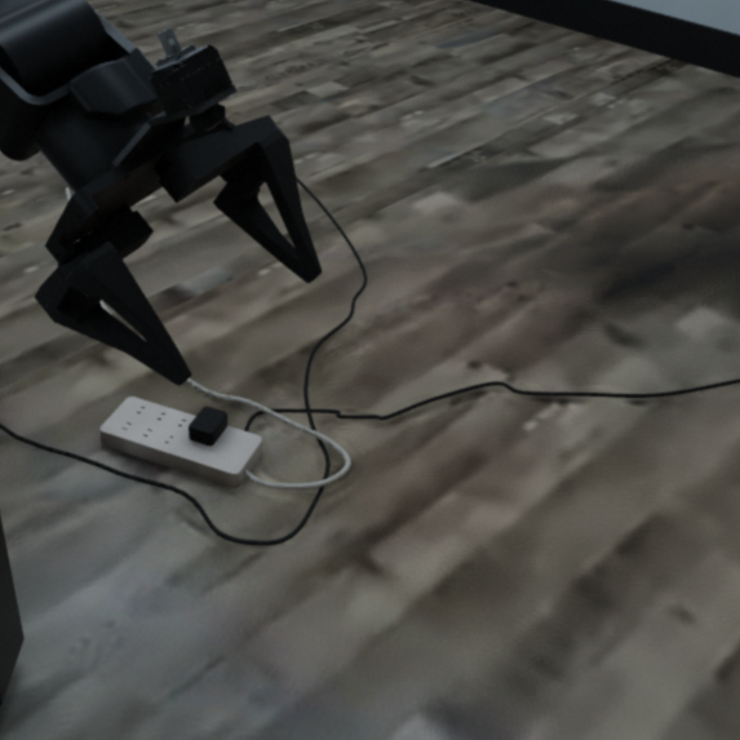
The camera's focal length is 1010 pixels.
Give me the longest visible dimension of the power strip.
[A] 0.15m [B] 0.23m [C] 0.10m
[B]
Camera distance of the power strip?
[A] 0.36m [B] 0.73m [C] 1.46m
[C]
